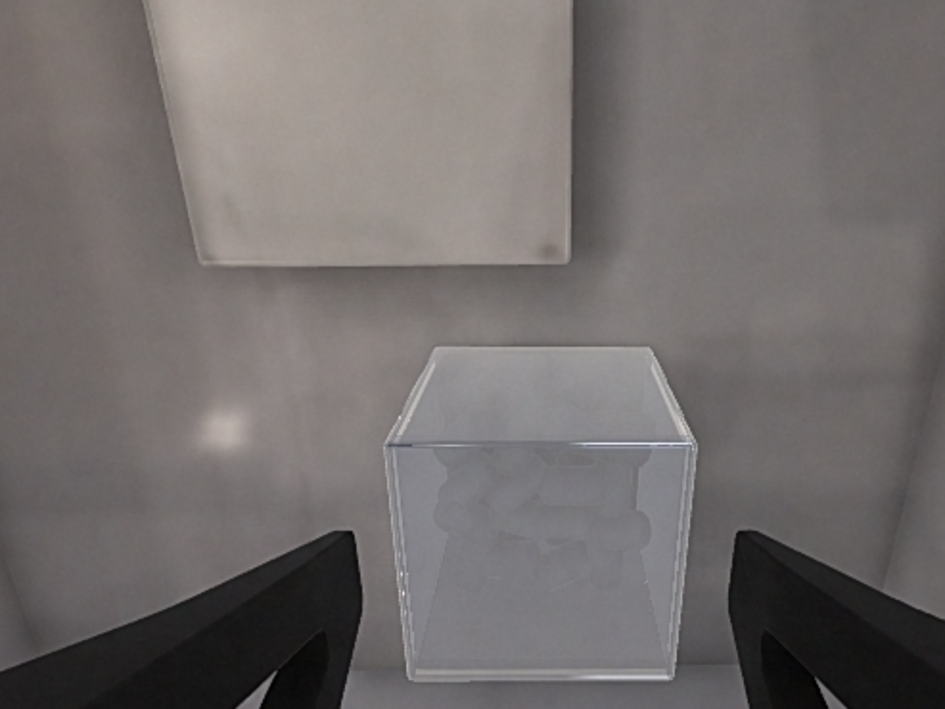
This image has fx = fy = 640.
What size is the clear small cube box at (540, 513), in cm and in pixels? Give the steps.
Actual span ≈ 5.7 cm
Edge pixels: (540, 347), (540, 680)
Span in pixels = 680 - 347 = 333 px
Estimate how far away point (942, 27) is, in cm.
10.5
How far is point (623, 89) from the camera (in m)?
0.11
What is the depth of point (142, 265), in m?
0.12
